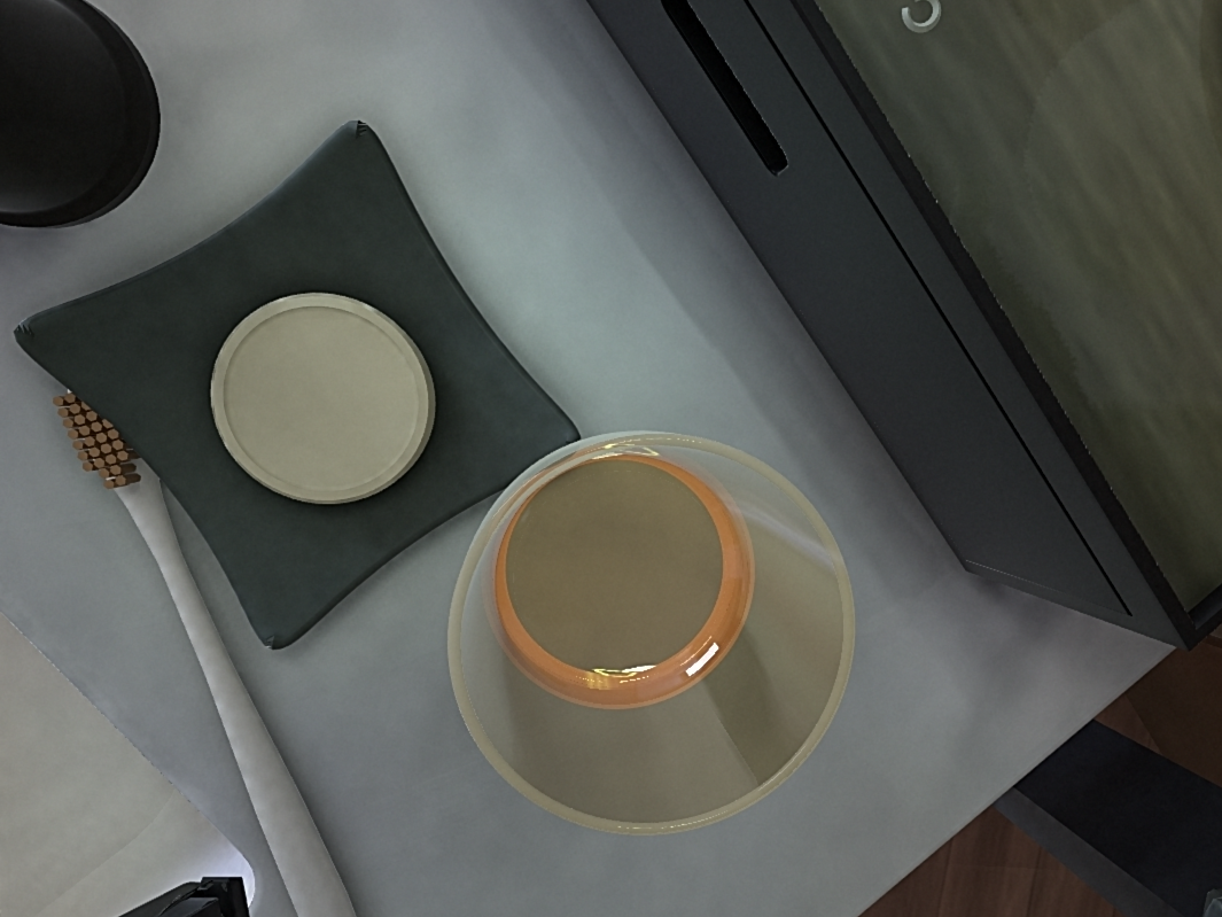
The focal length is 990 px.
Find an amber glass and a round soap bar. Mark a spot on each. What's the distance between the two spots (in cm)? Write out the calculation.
Amber glass: at (583, 680), depth ≈ 23.7 cm
Round soap bar: at (290, 372), depth ≈ 20.8 cm
Difference across the image ≈ 9.0 cm
Depth difference = 23.7 - 20.8 = 2.9 cm
Distance = √(difference across the image² + depth difference²) = √(9.0² + 2.9²) = 9.5 cm
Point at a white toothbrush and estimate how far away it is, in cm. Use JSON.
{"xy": [329, 911], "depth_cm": 24.0}
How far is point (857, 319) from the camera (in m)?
0.214
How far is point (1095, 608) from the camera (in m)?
0.206
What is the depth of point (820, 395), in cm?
25.6
